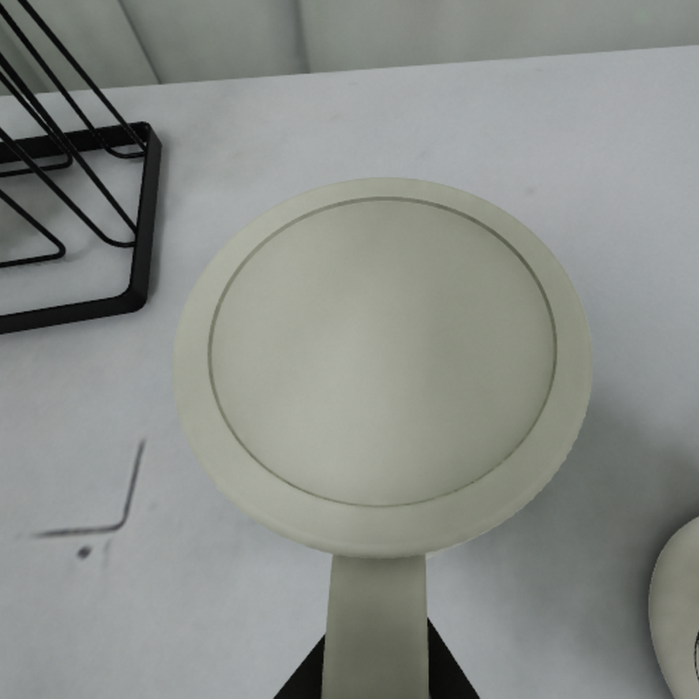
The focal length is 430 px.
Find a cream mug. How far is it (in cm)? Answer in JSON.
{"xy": [434, 359], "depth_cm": 8.1}
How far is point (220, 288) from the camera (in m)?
0.09
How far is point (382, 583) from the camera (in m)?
0.07
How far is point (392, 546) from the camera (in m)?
0.07
